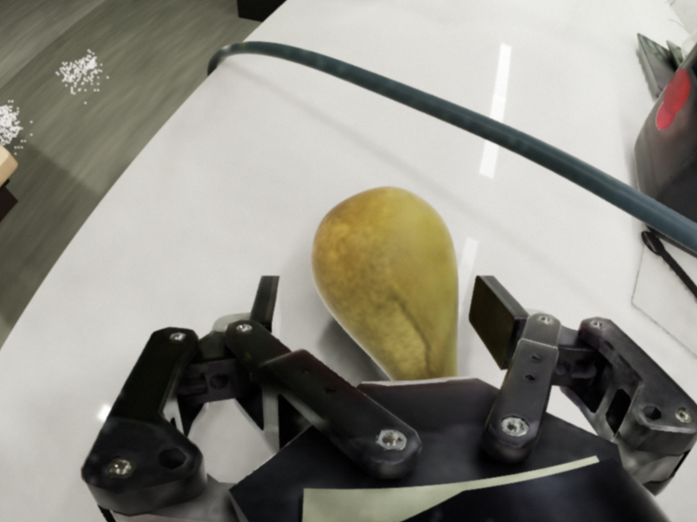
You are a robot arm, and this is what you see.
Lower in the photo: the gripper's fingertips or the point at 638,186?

the gripper's fingertips

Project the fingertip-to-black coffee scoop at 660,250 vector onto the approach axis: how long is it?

4.6 cm

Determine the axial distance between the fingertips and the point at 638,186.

9.1 cm

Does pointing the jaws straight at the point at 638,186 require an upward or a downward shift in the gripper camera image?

up

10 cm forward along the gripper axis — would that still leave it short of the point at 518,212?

no

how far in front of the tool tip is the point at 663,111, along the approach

7.7 cm

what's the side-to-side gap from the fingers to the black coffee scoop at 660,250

right by 22.2 cm

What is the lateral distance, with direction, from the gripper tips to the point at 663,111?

right by 23.7 cm

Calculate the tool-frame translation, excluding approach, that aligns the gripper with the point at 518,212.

right by 10.5 cm, then up by 1.3 cm

